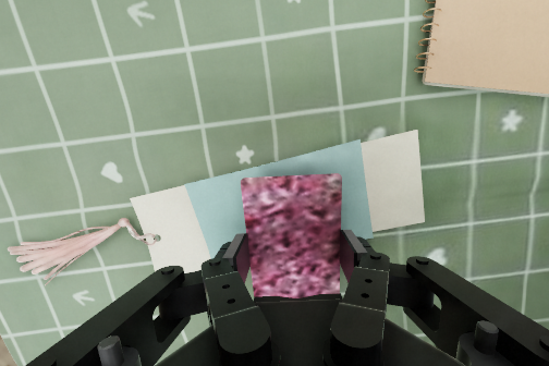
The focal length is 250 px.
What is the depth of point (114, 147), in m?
0.175
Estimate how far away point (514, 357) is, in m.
0.066
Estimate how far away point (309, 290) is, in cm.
16.4
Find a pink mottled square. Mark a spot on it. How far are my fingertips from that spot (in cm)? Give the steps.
Where the fingertips would meet: pixel (294, 248), depth ≈ 15.6 cm
Pink mottled square: pixel (302, 236), depth ≈ 15.5 cm
Ahead = object depth - fingertip depth = 15.5 - 15.6 = -0.1 cm
Right of the fingertips ≈ 0.5 cm
Down from the fingertips ≈ -0.7 cm
Total distance = √(ahead² + right² + down²) = √((-0.1)² + 0.5² + (-0.7)²) = 0.9 cm
